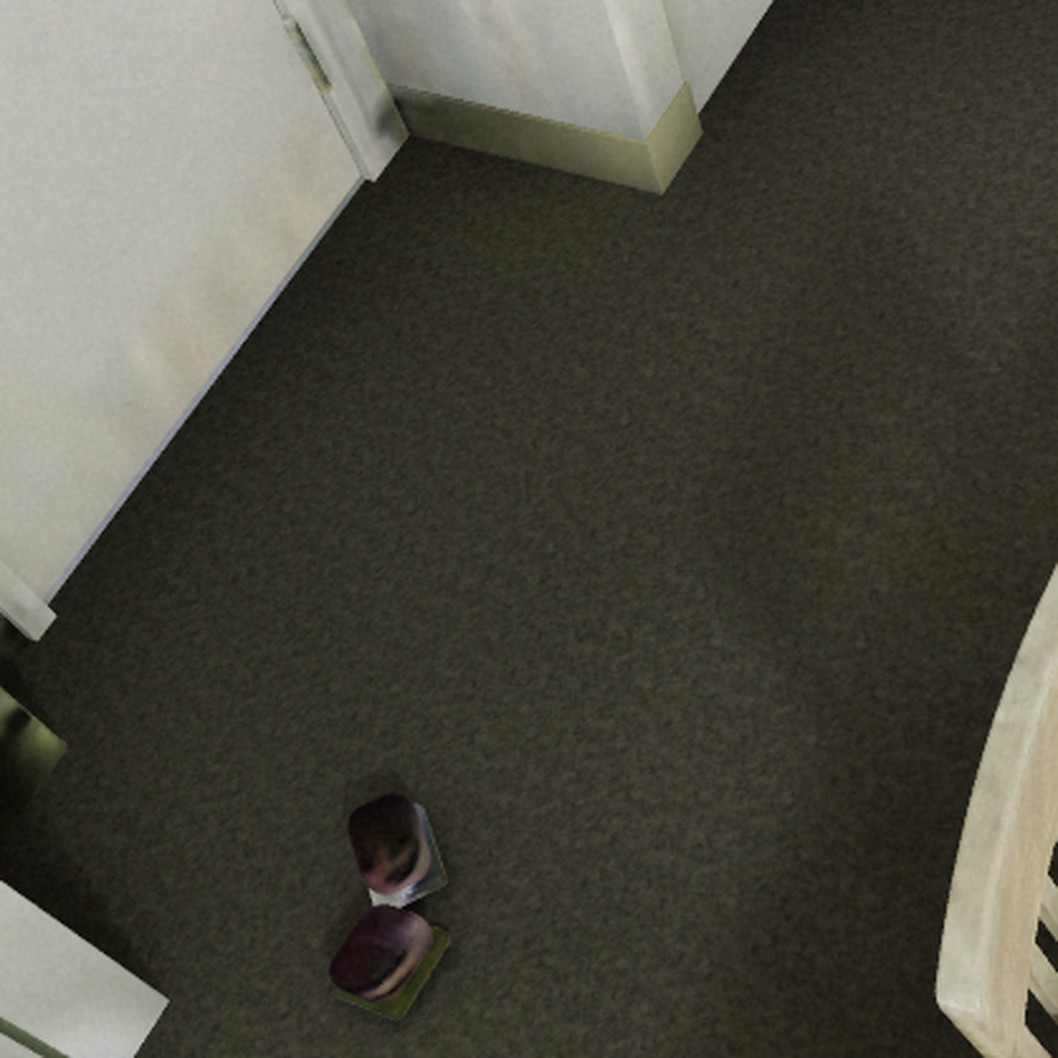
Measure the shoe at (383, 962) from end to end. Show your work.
Actual size ≈ 13.8 cm
Opposite edges: (358, 1004), (412, 914)
Size in pixels = √((412 - 358)² + (1004 - 914)²) = 105 px
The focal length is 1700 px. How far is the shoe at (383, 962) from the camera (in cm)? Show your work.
Depth = focal length × actual size / size in pixels = 1700 × 13.8 / 105 = 223.4 cm
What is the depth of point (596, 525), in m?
2.45
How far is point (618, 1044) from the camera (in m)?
2.06
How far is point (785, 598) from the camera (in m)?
2.33
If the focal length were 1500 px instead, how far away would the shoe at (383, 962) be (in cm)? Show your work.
Depth = focal length × actual size / size in pixels = 1500 × 13.8 / 105 = 197.1 cm
